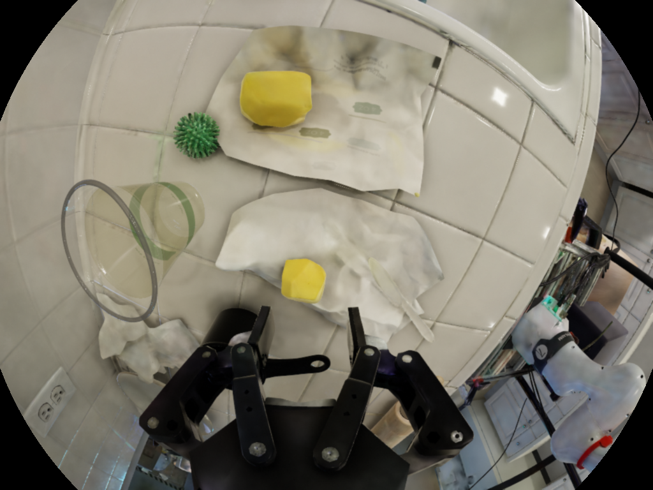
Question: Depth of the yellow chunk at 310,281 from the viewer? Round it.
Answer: The yellow chunk at 310,281 sits about 0.18 meters away.

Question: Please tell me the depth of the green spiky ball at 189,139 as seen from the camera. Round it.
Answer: Depth: 0.15 meters.

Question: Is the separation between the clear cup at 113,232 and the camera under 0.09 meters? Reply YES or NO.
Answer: NO.

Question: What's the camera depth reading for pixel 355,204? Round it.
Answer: 0.20 meters, roughly.

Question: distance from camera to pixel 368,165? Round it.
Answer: Estimated at 0.18 meters.

